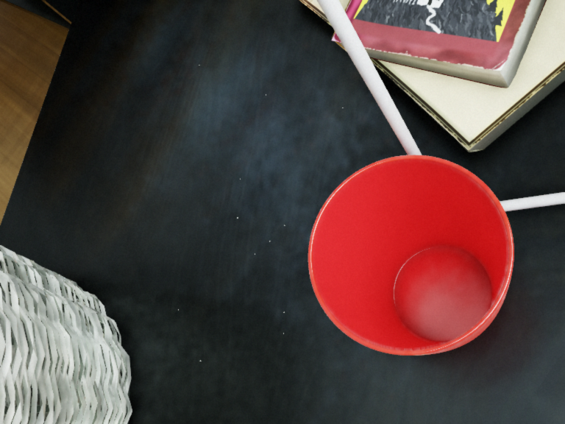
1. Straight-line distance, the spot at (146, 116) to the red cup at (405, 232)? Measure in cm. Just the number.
22.3
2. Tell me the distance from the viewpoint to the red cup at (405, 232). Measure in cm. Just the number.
28.8
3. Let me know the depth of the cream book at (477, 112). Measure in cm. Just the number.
30.6
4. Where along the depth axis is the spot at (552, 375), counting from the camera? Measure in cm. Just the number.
27.2
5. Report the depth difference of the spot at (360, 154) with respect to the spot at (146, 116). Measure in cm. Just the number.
-7.5
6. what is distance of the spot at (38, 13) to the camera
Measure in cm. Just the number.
111.0
